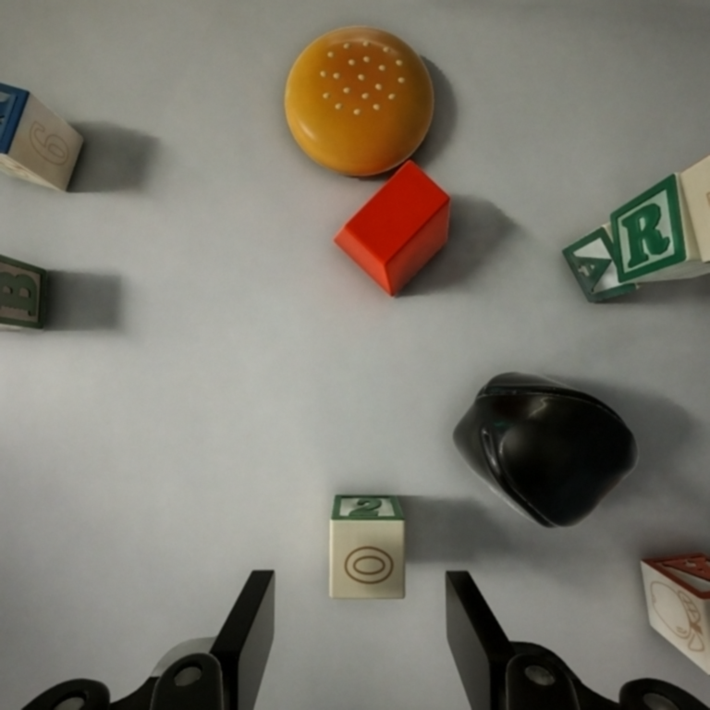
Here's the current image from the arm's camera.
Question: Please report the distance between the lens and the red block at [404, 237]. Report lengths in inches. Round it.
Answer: 6 in

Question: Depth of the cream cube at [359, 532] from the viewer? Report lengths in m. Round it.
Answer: 0.14 m

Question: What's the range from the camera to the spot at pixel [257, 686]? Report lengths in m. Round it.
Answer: 0.09 m

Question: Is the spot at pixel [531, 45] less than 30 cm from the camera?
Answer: yes

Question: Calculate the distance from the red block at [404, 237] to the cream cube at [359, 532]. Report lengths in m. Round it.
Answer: 0.12 m

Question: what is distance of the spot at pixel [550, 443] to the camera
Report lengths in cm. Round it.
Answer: 12 cm

